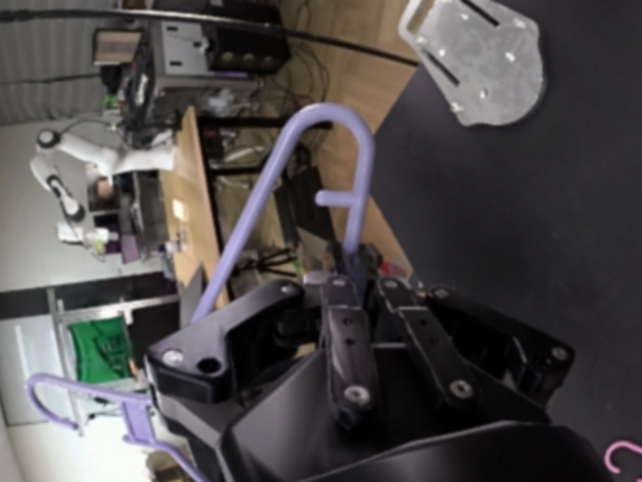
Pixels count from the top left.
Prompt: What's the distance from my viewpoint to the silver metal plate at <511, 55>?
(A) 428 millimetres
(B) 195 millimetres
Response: A

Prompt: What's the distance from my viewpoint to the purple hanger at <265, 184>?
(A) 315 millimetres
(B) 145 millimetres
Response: B

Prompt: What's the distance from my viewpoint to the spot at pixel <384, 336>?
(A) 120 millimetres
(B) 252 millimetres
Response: A

